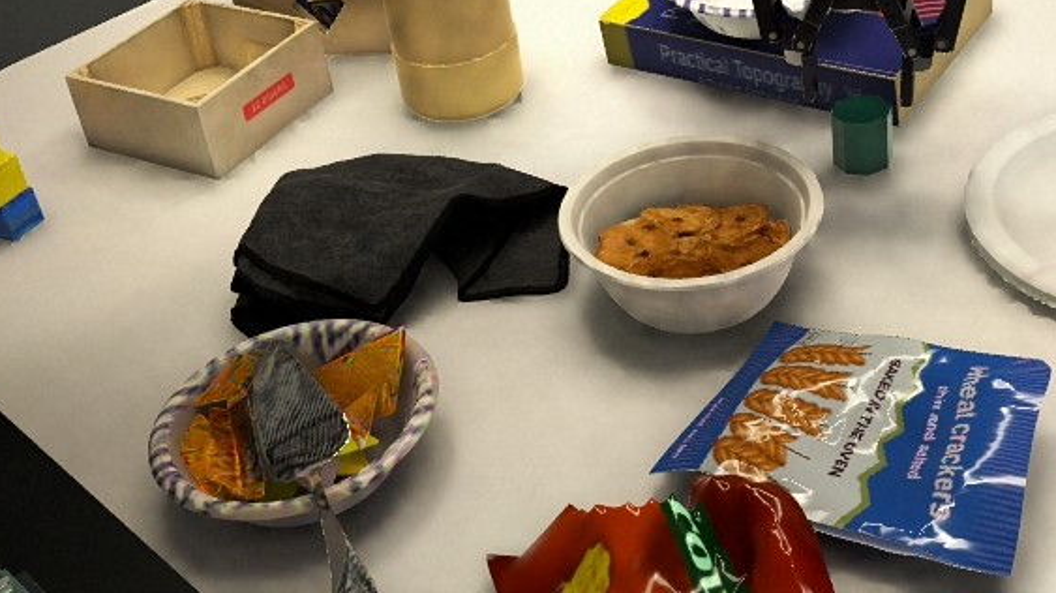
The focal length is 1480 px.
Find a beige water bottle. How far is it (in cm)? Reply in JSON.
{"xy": [458, 17], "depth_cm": 104.2}
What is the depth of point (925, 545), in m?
0.677
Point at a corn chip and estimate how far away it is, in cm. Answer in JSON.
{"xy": [383, 363], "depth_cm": 80.9}
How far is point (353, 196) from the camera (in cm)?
93.8
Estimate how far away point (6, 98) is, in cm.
118.8
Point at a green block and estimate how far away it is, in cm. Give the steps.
Position in the image: (856, 122)
Edges: (861, 96), (861, 174)
Span in pixels = 174 - 96 = 78 px
True span ≈ 5.2 cm
Depth = focal length · true span / span in pixels = 1480 · 5.2 / 78 = 98.7 cm
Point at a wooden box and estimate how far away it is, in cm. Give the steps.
Position in the image: (192, 57)
Edges: (105, 150), (311, 20)
Span in pixels = √((311 - 105)² + (150 - 20)²) = 244 px
True span ≈ 17.9 cm
Depth = focal length · true span / span in pixels = 1480 · 17.9 / 244 = 108.6 cm
